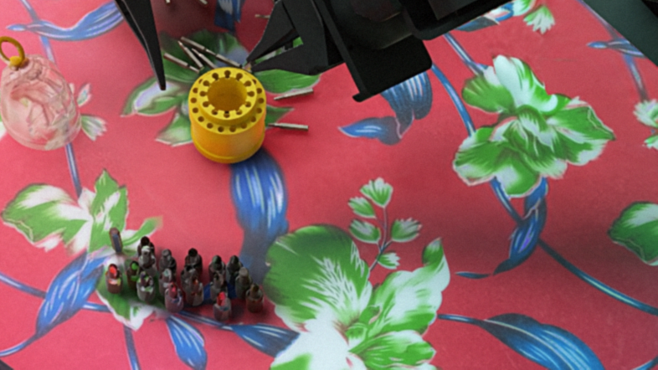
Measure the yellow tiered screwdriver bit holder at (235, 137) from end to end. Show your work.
Physical size ≈ 6.5 cm
Edges: (227, 66), (227, 163)
Size in the image = 163 - 66 = 97 px
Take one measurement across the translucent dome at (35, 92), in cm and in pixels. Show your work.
Physical size ≈ 4.6 cm
Edges: (0, 94), (71, 90)
Size in the image = sqrt((71 - 0)^2 + (94 - 90)^2) = 71 px
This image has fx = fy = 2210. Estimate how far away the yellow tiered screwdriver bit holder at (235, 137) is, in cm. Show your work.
Distance = focal length * physical size / size in the image = 2210 * 6.5 / 97 = 148.1 cm
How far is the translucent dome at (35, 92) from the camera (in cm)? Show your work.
Distance = focal length * physical size / size in the image = 2210 * 4.6 / 71 = 143.2 cm
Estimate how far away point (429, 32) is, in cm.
124.3
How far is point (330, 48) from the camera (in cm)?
129.3
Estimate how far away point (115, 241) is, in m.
1.411
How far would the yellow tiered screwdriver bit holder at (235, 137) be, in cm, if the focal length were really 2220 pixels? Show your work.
Distance = focal length * physical size / size in the image = 2220 * 6.5 / 97 = 148.8 cm
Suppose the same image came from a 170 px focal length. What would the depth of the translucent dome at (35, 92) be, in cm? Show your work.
Distance = focal length * physical size / size in the image = 170 * 4.6 / 71 = 11.0 cm
